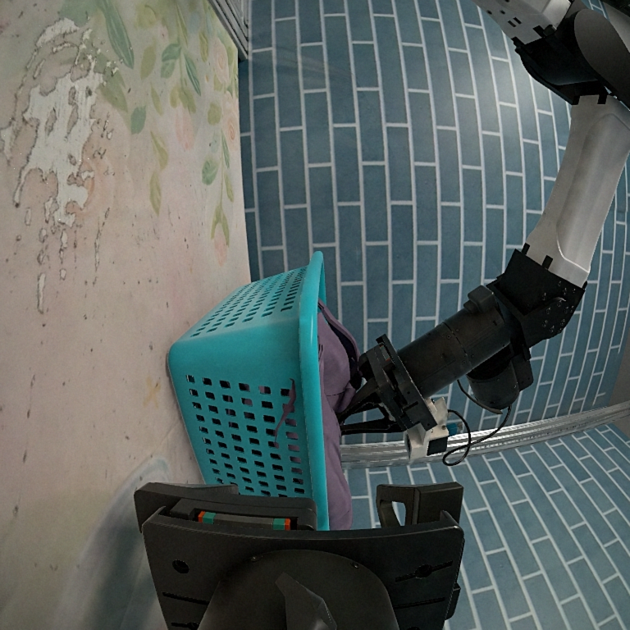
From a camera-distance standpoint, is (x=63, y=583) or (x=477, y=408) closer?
(x=63, y=583)

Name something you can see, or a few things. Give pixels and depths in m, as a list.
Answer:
- turquoise plastic basket (249, 357): 0.183 m

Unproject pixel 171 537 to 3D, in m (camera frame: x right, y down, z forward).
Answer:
(-0.044, 0.069, 0.077)

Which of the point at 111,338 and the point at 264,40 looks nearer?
the point at 111,338

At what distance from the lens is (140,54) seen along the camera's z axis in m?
0.146

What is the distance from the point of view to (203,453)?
22.3 centimetres

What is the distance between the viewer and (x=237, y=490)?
6.71 inches

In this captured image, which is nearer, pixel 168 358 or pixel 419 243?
pixel 168 358

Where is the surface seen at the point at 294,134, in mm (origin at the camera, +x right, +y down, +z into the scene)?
(-32, -275, 444)

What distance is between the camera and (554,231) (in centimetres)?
23.1

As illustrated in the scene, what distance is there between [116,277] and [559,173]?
36.7cm

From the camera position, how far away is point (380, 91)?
1.360 ft

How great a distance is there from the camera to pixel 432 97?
41.1 centimetres

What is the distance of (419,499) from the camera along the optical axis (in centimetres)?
10.6

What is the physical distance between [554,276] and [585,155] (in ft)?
0.384

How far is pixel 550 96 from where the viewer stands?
383 millimetres

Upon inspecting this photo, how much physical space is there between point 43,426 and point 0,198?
91mm

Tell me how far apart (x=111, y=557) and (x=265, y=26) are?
26.19 inches
